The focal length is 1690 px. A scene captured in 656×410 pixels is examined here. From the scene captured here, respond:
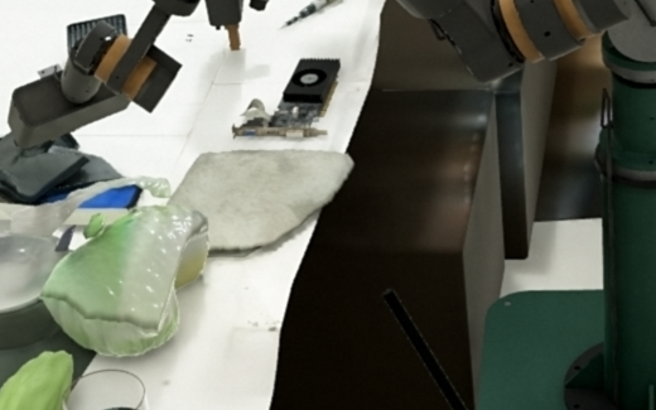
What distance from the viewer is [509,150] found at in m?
3.12

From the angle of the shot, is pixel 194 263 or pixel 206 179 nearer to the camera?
pixel 194 263

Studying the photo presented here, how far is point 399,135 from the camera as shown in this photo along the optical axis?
2.92 m

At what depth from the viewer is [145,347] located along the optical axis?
1.86 meters

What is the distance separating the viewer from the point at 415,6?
65.95 inches

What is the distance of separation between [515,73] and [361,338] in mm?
613

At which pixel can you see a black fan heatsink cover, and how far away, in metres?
(310, 81), 2.285 metres

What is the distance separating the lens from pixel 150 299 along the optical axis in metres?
1.83

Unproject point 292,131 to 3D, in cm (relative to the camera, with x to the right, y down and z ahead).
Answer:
(-4.7, -9.4, 219.8)

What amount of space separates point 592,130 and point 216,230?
1711 mm

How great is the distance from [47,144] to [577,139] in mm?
1627

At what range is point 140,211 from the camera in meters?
1.92

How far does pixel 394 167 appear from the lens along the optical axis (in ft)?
9.34

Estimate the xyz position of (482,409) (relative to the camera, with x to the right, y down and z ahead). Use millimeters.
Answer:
(231, 308, 2564)

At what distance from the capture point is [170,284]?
1.84m

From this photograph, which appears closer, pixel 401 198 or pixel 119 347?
pixel 119 347

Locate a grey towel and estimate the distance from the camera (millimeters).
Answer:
(256, 179), 2099 millimeters

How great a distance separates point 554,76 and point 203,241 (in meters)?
1.92
